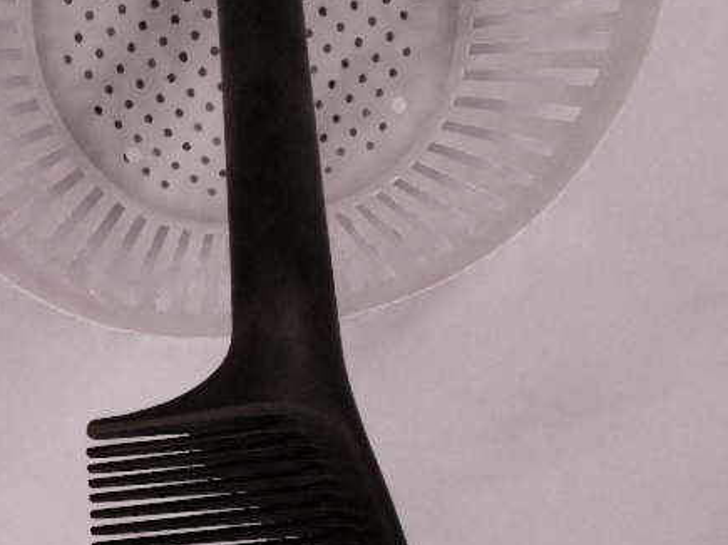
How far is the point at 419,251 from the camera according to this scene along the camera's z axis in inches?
6.00

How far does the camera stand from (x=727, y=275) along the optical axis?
25.8cm

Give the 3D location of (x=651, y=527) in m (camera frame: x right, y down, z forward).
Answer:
(0.121, 0.112, 0.286)

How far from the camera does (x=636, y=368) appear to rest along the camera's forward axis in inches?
10.35

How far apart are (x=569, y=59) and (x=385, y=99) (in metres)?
0.07

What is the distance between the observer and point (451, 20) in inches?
8.39

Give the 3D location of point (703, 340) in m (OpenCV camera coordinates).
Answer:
(0.125, 0.029, 0.265)

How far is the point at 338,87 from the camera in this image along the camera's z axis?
21.1 centimetres

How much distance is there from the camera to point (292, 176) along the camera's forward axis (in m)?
0.12

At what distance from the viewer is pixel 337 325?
0.375 ft

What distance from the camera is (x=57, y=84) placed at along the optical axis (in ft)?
0.64
